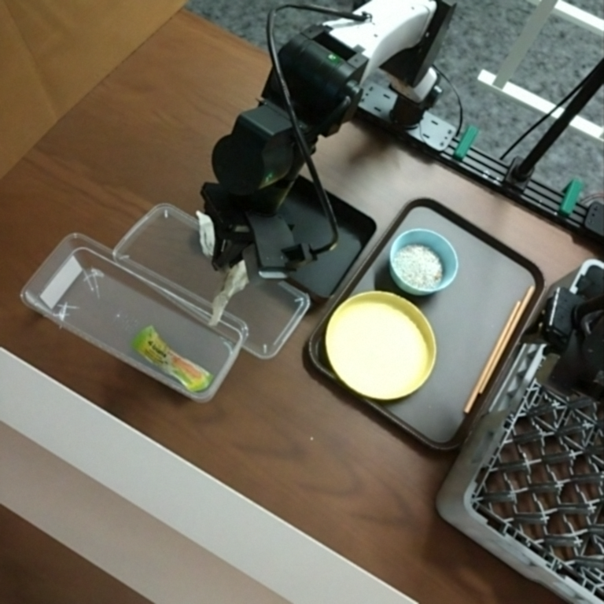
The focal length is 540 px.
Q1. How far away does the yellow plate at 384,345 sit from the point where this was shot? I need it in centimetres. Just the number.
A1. 91.0

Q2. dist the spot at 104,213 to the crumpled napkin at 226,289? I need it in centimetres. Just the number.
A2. 37.8

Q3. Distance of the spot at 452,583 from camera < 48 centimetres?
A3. Nope

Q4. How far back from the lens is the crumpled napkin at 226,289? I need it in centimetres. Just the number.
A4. 70.3

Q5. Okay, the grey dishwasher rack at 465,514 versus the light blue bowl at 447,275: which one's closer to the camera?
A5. grey dishwasher rack

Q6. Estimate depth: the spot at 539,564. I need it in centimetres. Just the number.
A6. 71.9

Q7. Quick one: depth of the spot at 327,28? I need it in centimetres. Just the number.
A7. 52.6

